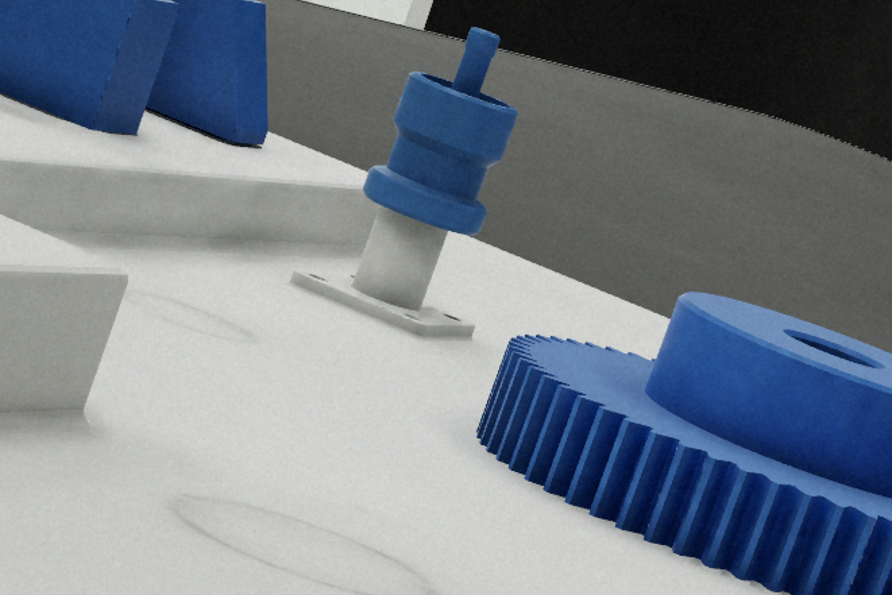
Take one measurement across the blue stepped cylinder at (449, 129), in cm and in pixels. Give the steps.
Actual size ≈ 2.3 cm
Endpoints: (417, 219), (486, 31)
Apparent size = √((486 - 417)² + (219 - 31)²) = 200 px
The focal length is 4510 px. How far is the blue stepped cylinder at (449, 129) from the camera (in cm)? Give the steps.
Depth = focal length × actual size / apparent size = 4510 × 2.3 / 200 = 51.9 cm
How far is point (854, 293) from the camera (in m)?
0.815
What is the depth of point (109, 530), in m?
0.346
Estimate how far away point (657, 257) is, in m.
0.754
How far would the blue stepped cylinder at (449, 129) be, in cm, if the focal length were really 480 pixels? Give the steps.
Depth = focal length × actual size / apparent size = 480 × 2.3 / 200 = 5.5 cm
